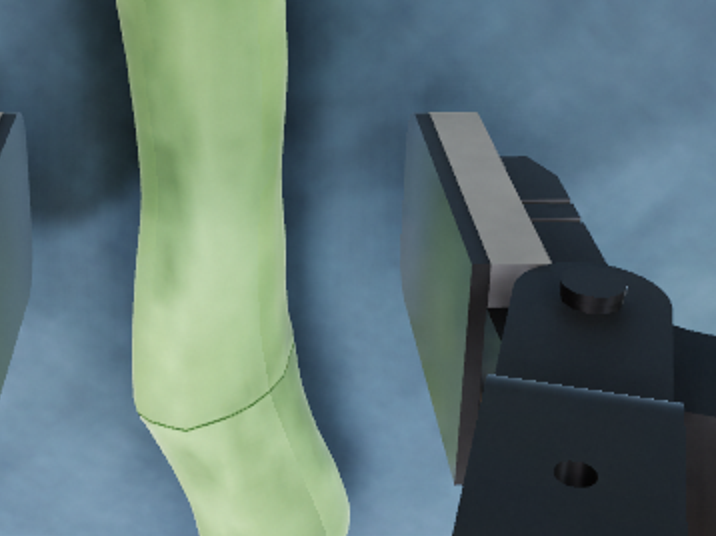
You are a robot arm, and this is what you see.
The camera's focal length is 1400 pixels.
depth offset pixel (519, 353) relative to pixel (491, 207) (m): -0.024
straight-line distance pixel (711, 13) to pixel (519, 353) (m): 0.063
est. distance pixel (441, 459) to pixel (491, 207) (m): 0.069
